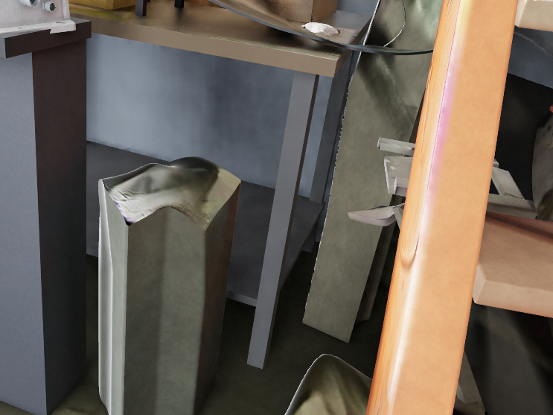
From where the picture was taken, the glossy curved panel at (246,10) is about 42.6 in away.
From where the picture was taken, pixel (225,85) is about 71.2 in away.
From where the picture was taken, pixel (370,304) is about 62.2 in away.
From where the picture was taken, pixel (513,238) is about 28.1 in away.
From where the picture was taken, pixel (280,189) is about 45.8 in away.
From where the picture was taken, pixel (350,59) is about 63.4 in away.
